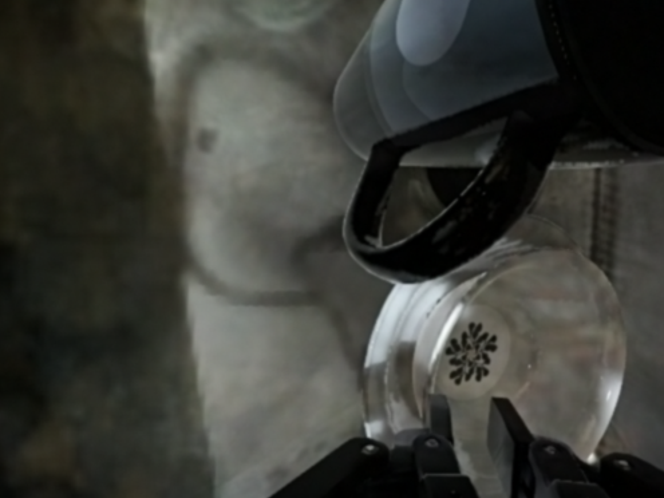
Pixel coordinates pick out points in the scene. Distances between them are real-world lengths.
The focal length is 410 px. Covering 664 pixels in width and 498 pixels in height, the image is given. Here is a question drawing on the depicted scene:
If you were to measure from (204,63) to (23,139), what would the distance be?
78 mm

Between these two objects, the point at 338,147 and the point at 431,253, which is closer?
the point at 431,253

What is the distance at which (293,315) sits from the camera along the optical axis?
228 mm

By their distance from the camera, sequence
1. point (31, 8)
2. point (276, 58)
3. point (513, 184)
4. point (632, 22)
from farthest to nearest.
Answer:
point (276, 58)
point (31, 8)
point (632, 22)
point (513, 184)

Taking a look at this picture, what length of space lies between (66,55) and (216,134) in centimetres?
5.9

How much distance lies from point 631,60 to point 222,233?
183 millimetres

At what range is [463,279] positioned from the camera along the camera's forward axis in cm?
25.5

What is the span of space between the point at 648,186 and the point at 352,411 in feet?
0.842

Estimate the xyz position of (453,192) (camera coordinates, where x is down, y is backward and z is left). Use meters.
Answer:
(-0.040, -0.288, -0.089)

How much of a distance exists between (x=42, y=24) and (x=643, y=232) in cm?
35.2

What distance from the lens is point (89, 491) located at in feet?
0.658

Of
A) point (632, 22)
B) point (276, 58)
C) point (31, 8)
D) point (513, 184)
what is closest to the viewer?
point (513, 184)

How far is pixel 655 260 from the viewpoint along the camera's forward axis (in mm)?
258

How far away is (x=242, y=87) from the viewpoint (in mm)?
214

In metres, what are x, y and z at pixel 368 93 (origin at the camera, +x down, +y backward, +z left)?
(-0.058, -0.161, -0.016)

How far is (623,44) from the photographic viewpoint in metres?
0.132

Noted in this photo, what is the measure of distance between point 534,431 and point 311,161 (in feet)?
0.710

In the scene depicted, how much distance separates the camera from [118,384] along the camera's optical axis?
0.203 metres

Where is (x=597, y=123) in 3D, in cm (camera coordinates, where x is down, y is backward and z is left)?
(-2.6, -8.0, -5.6)

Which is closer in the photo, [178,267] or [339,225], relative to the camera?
[178,267]

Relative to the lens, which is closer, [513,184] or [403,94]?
[513,184]

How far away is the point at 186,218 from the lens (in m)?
0.209

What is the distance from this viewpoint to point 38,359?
19.3cm
